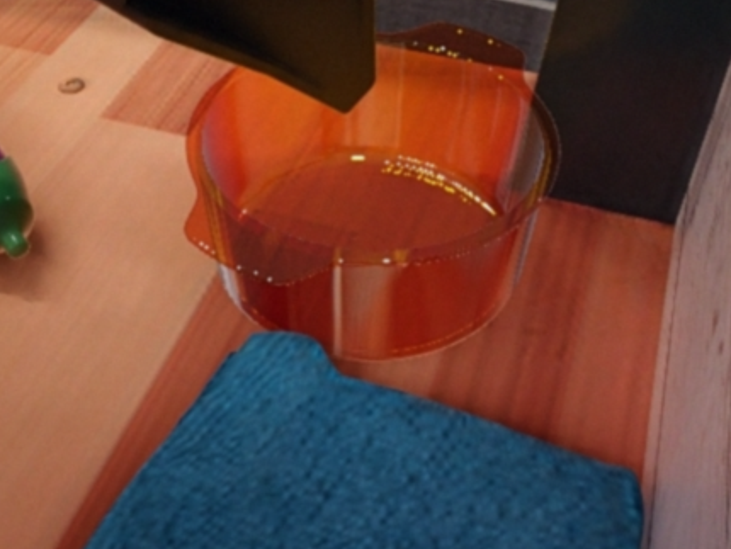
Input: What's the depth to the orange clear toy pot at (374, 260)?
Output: around 7.5 in
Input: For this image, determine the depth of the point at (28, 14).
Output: around 12.7 in
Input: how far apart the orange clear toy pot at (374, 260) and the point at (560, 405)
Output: around 2.3 in
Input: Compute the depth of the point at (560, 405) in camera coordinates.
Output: around 8.4 in
